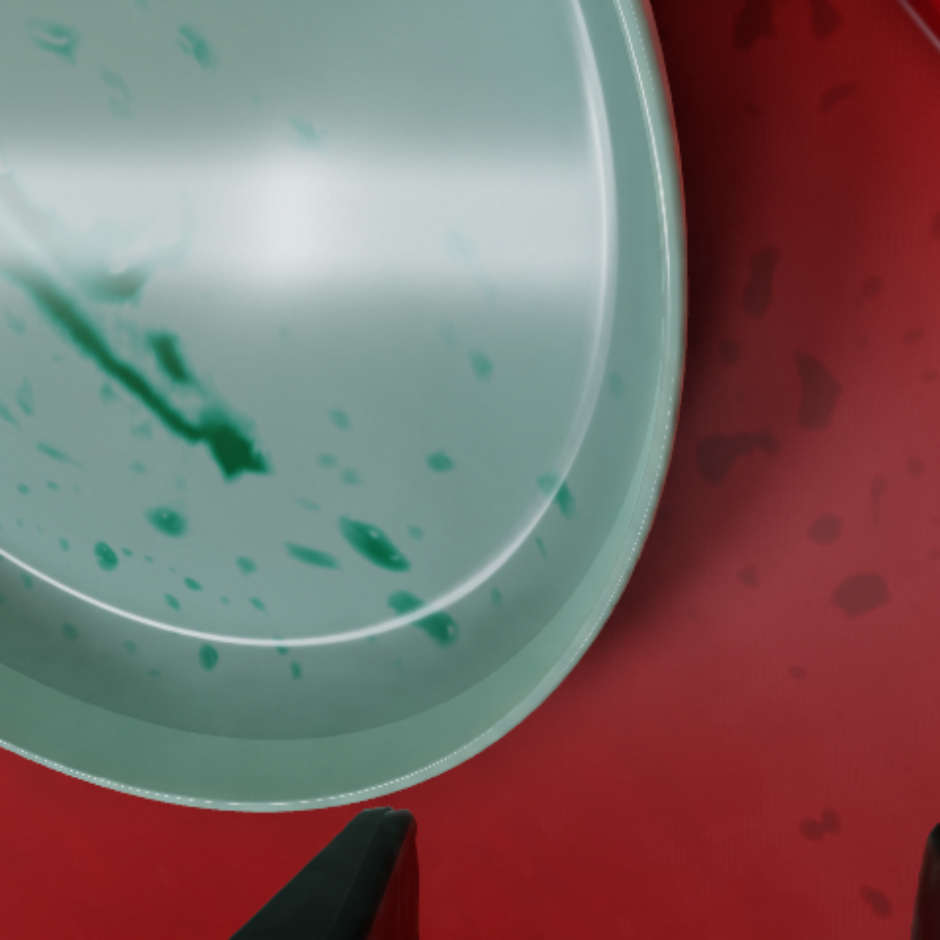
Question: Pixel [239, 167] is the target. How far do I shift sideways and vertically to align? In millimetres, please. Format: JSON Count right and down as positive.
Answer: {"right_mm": -52, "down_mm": -13}

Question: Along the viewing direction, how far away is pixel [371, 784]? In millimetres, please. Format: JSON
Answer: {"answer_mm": 202}

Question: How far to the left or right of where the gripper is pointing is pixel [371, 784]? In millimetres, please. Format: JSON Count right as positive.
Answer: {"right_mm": -38}

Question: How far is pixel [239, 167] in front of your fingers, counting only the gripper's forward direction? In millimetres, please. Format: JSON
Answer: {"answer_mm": 111}

